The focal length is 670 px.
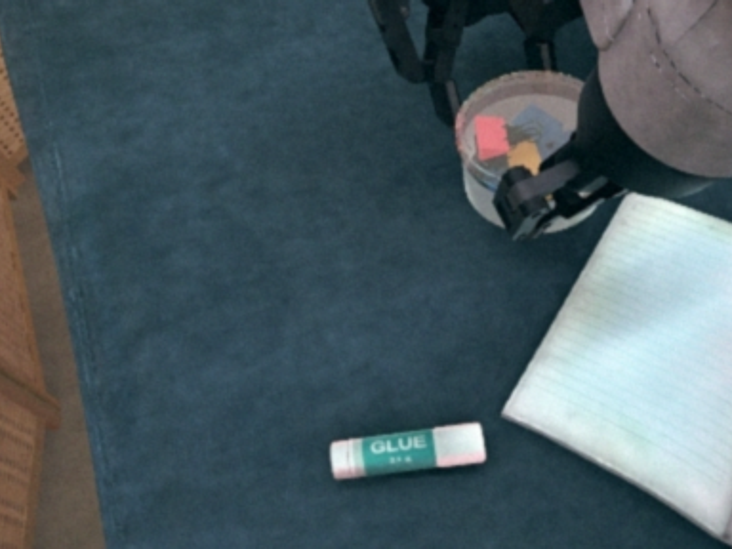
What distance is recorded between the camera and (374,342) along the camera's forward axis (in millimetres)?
479

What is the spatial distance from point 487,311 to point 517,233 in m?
0.133

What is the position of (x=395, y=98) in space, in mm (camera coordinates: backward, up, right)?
(-600, 158, 27)

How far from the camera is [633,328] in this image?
446mm

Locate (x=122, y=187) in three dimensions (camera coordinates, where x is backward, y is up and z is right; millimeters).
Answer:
(-587, 75, -209)

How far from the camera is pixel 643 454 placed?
0.401 metres

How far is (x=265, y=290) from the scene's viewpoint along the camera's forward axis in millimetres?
513

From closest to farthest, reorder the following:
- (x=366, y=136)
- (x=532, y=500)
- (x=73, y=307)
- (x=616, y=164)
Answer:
(x=616, y=164)
(x=532, y=500)
(x=73, y=307)
(x=366, y=136)

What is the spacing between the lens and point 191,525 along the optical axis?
0.430 m

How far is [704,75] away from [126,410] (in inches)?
16.41

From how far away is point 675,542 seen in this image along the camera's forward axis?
1.268 ft

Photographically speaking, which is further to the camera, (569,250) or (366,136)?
(366,136)

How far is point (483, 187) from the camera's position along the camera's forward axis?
0.431 metres

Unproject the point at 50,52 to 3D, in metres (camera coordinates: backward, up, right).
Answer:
(-0.696, 0.226, -0.321)

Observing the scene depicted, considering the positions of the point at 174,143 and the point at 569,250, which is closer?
the point at 569,250

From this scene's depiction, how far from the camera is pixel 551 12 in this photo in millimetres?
275

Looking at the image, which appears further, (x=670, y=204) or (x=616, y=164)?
(x=670, y=204)

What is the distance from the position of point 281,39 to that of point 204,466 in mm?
416

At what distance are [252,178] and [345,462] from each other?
26.7 centimetres

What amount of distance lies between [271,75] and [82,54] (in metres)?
0.206

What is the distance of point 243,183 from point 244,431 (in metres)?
0.217

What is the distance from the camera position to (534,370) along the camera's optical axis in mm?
443

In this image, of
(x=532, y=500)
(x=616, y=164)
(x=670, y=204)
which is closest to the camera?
(x=616, y=164)
